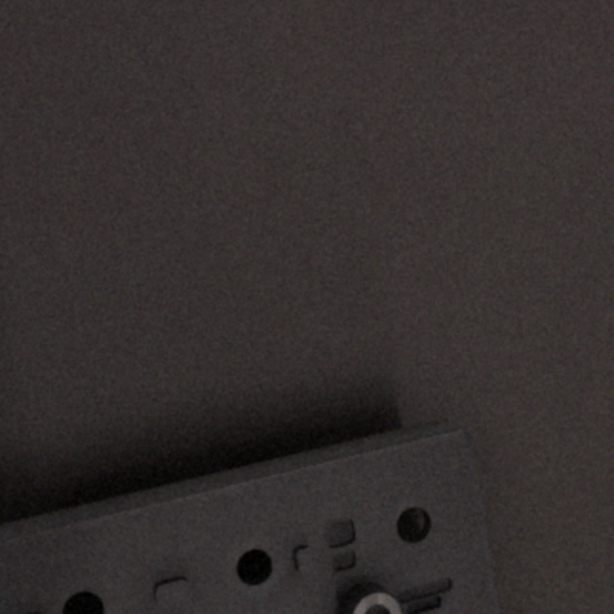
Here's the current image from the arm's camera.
range to the spot at x=527, y=38 ... 33 cm
range to the spot at x=151, y=2 ... 30 cm
range to the spot at x=213, y=398 ... 31 cm
